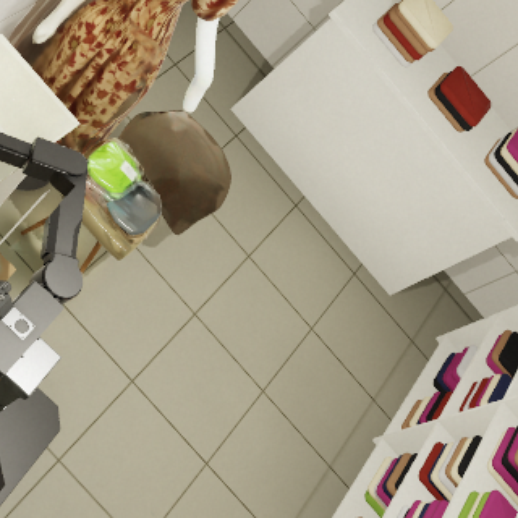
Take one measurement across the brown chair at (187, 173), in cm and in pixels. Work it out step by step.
Actual size ≈ 48.0 cm
Edge pixels: (152, 111), (210, 214)
Size in the image = √((210 − 152)² + (214 − 111)²) = 118 px
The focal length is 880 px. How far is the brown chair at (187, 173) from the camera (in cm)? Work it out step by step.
Distance from the camera = focal length × actual size ÷ size in the image = 880 × 48.0 ÷ 118 = 358.0 cm
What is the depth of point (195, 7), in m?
2.777
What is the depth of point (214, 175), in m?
3.472
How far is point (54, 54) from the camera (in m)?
3.039
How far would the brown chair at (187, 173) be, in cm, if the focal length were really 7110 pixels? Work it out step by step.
Distance from the camera = focal length × actual size ÷ size in the image = 7110 × 48.0 ÷ 118 = 2892.2 cm
